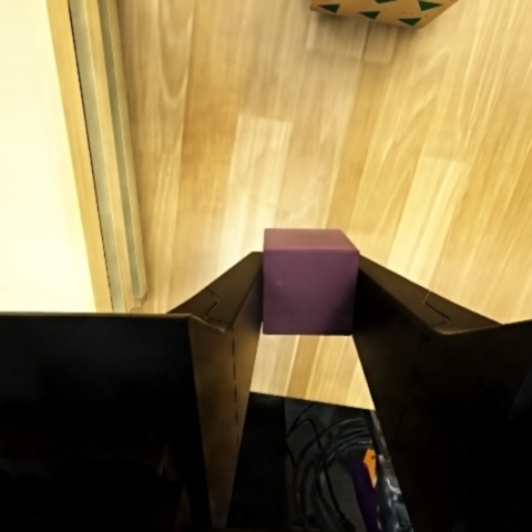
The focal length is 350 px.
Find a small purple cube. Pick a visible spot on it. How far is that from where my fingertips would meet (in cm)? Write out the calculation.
Where the fingertips would meet: at (297, 268), depth ≈ 11.5 cm
Small purple cube: at (309, 256), depth ≈ 9.2 cm
Ahead = object depth − fingertip depth = 9.2 − 11.5 = -2.3 cm
Right of the fingertips ≈ 0.1 cm
Down from the fingertips ≈ -0.3 cm
Total distance = √(ahead² + right² + down²) = √((-2.3)² + 0.1² + (-0.3)²) = 2.3 cm
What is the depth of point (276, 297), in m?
0.096
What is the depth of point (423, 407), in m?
0.065
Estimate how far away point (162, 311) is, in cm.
21.2
